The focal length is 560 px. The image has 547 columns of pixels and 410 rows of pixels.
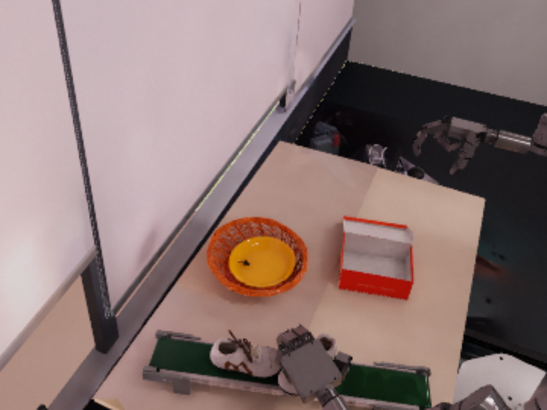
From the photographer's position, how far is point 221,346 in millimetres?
1400

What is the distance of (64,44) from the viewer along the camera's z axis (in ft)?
3.944

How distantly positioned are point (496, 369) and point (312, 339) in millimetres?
914

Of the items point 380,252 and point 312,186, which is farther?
point 312,186

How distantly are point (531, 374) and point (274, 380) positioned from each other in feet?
3.282

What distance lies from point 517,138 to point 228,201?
4.276 feet

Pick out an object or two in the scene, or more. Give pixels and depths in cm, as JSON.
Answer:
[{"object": "yellow plate", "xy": [268, 257], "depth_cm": 172.3}, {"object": "orange wicker basket", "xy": [222, 277], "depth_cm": 157.9}, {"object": "green conveyor belt", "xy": [177, 359], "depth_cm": 138.6}]

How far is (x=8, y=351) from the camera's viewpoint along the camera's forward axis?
131.0 centimetres

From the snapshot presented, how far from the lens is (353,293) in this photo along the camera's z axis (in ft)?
5.447

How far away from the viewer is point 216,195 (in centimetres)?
251.1

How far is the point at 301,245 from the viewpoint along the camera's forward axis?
1.691 m

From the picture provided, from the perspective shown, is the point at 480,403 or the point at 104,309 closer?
the point at 480,403

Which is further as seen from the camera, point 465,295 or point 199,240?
point 199,240

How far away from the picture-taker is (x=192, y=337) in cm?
143.1

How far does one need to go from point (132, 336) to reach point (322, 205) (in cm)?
78.2

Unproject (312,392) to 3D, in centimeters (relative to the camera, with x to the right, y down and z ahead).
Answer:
(8.1, 38.7, 119.5)

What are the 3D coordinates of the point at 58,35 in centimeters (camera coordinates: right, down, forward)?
(-46.1, -36.3, 117.5)

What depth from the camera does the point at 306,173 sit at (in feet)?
6.797
